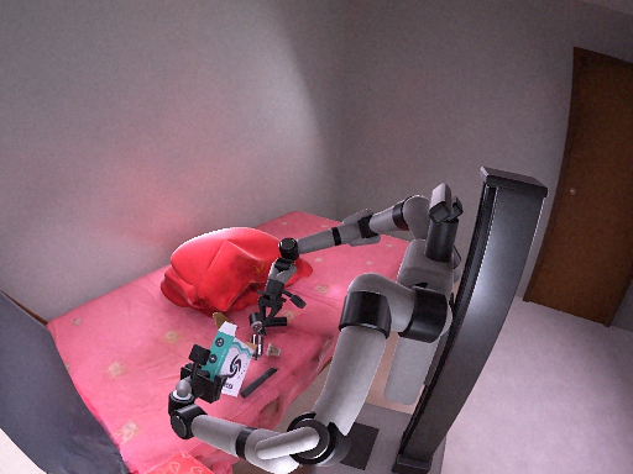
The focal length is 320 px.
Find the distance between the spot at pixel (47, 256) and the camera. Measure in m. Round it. It's 1.0 metres away.
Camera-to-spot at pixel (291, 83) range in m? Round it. 2.1 metres, roughly.
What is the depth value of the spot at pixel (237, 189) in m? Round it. Its depth is about 1.9 metres.
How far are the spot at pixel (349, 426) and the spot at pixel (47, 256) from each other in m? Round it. That's roughly 1.4 metres.
